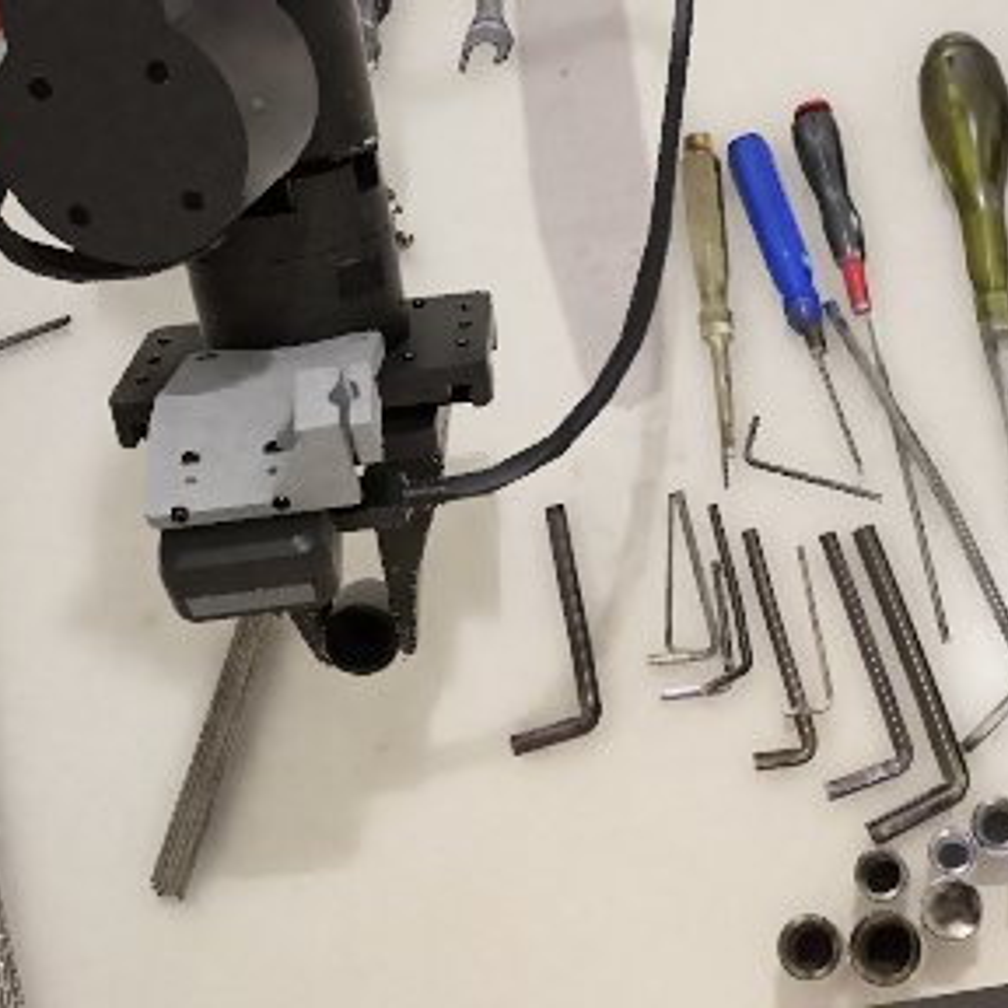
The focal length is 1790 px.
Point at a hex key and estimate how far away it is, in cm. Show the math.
Position in the image: (792, 687)
Edge pixels: (747, 529), (799, 706)
Apparent size = √((799 − 747)² + (706 − 529)²) = 184 px
Physical size ≈ 6.6 cm
Depth = focal length × physical size ÷ apparent size = 1790 × 6.6 ÷ 184 = 64.2 cm
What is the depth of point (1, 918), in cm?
64.0
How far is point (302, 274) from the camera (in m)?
0.47
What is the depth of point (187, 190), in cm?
39.1
